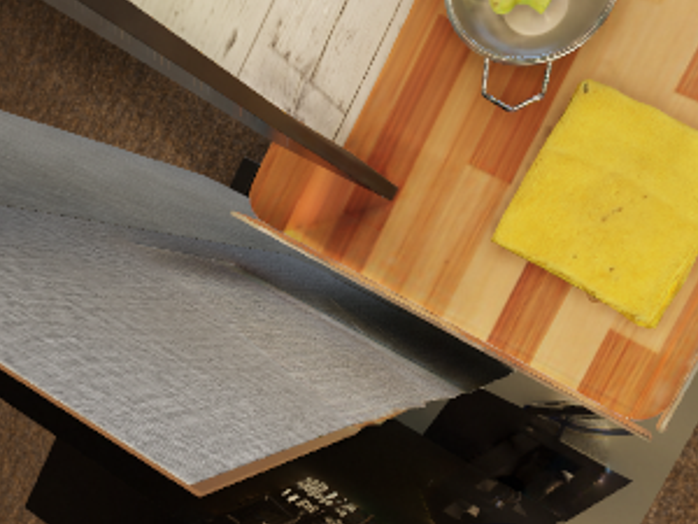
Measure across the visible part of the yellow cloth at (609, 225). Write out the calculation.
Actual span ≈ 10.3 cm
Opposite edges: (575, 286), (672, 117)
Span in pixels = sqrt((672 - 575)^2 + (286 - 117)^2) = 195 px
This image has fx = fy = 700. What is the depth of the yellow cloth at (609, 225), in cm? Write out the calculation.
Depth = focal length * actual span / span in pixels = 700 * 10.3 / 195 = 37.0 cm
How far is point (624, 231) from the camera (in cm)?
38.1
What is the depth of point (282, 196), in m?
0.441
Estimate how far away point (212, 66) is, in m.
0.252
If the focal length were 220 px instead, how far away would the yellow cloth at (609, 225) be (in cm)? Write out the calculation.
Depth = focal length * actual span / span in pixels = 220 * 10.3 / 195 = 11.6 cm
